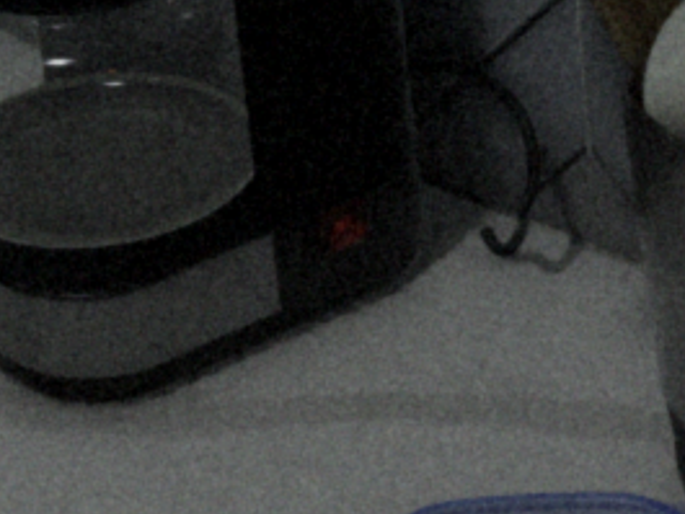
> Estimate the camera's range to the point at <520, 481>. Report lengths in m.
2.22
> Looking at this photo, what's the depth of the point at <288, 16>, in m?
2.26
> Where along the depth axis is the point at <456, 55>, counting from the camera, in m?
2.35
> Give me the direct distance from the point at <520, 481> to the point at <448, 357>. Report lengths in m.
0.09
